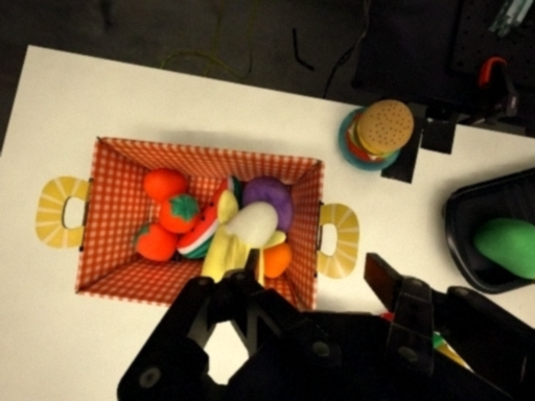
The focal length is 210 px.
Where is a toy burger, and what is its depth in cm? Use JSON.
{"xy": [375, 123], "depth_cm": 26.9}
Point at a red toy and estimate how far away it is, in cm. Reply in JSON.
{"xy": [161, 183], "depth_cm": 27.6}
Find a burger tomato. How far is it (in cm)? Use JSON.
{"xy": [358, 154], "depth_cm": 31.3}
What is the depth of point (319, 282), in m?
0.325
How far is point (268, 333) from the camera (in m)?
0.091
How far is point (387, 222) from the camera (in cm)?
32.8
